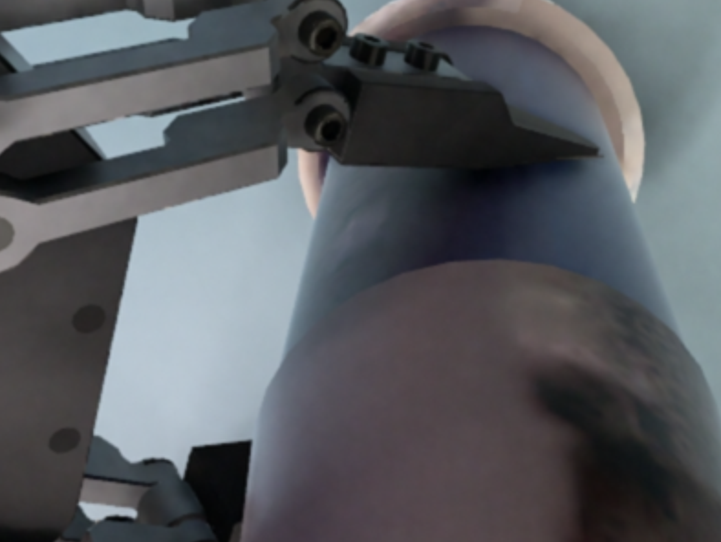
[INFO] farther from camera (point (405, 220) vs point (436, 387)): point (405, 220)
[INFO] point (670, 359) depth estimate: 138 mm
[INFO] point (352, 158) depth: 157 mm
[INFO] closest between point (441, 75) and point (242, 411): point (441, 75)
